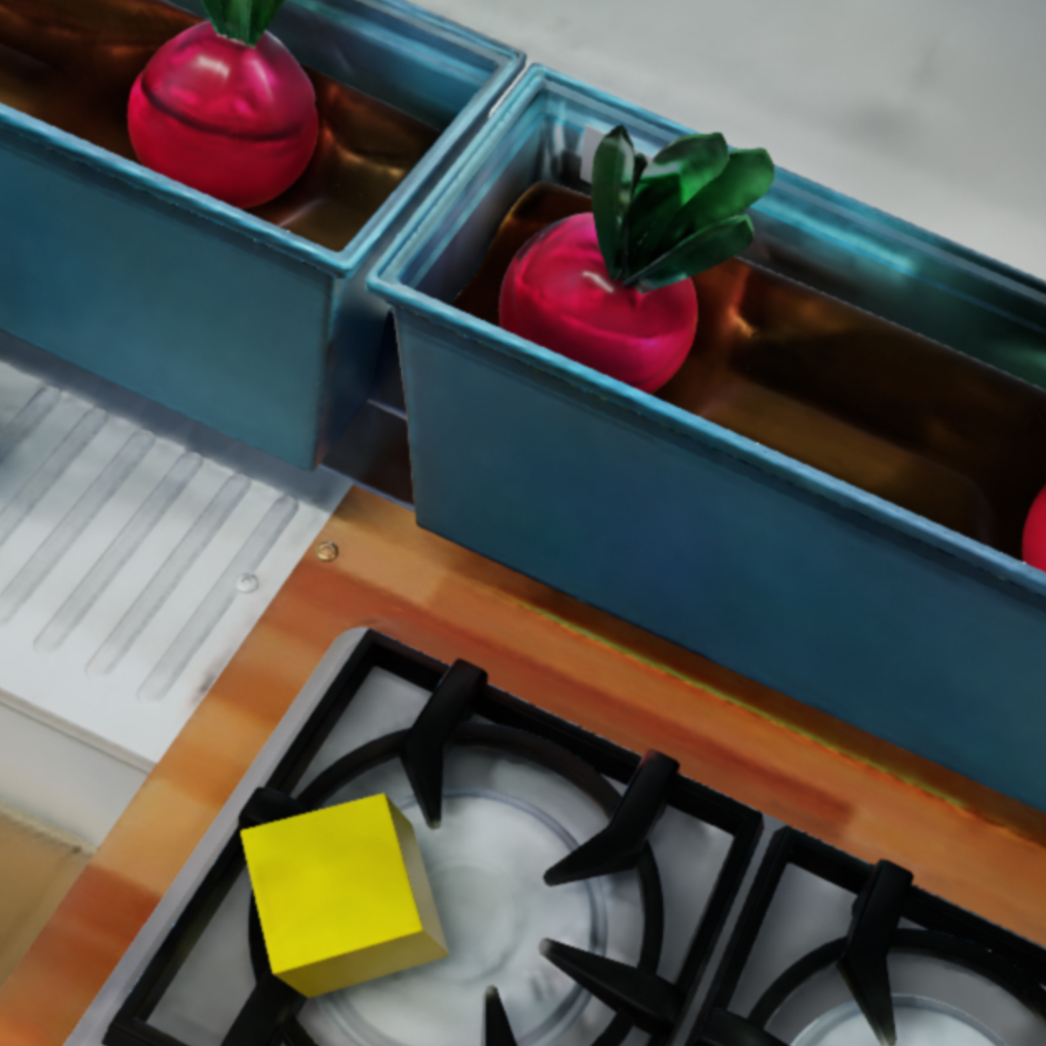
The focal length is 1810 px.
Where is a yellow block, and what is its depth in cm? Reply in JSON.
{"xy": [368, 915], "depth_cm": 47.1}
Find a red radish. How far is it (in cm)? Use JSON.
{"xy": [632, 304], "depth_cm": 47.8}
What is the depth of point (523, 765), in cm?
55.4
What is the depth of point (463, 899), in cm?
51.5
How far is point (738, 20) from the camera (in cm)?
170.8
